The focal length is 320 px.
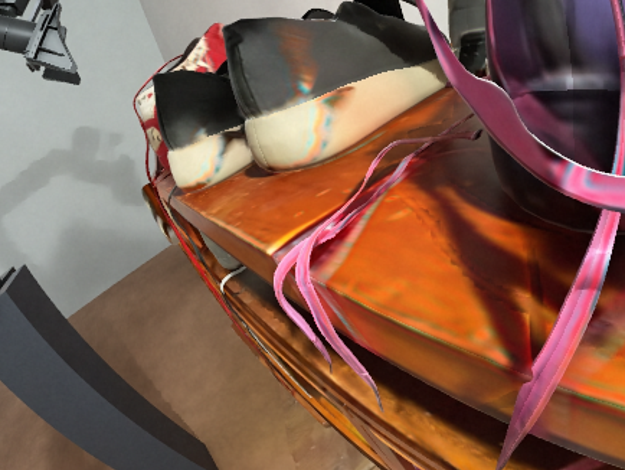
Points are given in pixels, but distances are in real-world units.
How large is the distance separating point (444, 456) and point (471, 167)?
16.3 cm

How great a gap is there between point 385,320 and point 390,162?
0.335 ft

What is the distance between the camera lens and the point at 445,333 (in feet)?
0.22

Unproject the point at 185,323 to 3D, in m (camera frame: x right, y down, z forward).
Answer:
(-0.546, 0.391, 1.290)

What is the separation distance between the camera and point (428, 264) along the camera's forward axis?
0.292ft

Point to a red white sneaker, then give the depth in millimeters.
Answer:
(150, 133), 424 millimeters

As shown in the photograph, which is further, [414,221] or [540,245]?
[414,221]

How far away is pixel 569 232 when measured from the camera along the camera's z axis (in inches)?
2.79

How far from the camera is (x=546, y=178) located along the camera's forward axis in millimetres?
41

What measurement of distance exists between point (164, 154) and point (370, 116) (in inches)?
14.01

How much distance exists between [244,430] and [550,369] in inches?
35.71

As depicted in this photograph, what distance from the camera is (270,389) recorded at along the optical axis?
0.86m

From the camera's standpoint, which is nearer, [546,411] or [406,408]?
[546,411]

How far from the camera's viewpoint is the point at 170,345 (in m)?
1.19

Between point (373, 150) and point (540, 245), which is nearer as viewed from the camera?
point (540, 245)

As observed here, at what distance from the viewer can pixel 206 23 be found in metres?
1.13

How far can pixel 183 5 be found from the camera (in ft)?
3.86

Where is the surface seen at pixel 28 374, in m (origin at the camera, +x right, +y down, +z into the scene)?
(-0.473, 0.250, 0.360)
